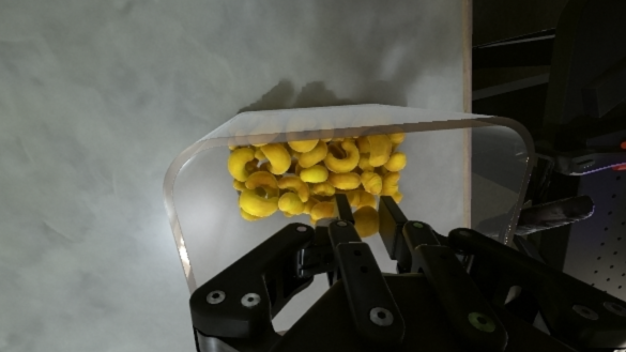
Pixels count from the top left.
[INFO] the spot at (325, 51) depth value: 23.6 centimetres
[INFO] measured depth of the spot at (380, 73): 24.8 centimetres
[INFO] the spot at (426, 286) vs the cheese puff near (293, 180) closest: the spot at (426, 286)
